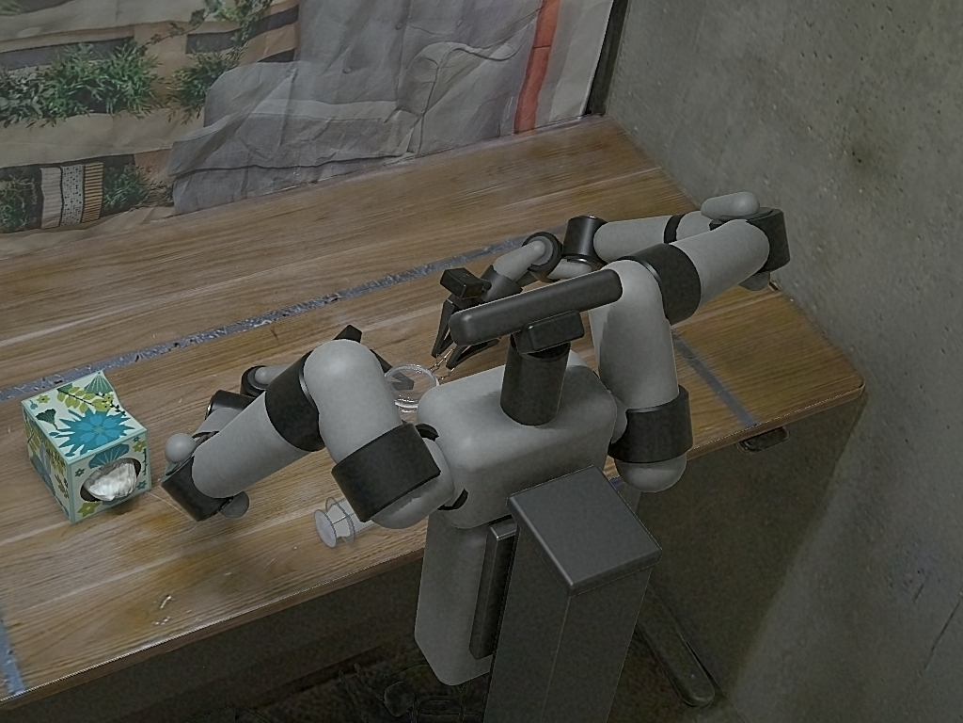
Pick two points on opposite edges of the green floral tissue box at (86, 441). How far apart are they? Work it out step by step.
Real size ≈ 16.6 cm
Endpoints: (61, 385), (115, 505)
Size in the image = √((115 − 61)² + (505 − 385)²) = 132 px
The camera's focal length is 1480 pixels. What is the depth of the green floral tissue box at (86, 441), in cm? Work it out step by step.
Distance = focal length × real size / size in the image = 1480 × 16.6 / 132 = 186.1 cm
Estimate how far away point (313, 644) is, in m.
2.80
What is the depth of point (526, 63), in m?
2.47
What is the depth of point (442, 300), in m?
2.23
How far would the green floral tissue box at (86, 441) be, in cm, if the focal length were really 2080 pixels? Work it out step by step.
Distance = focal length × real size / size in the image = 2080 × 16.6 / 132 = 261.6 cm
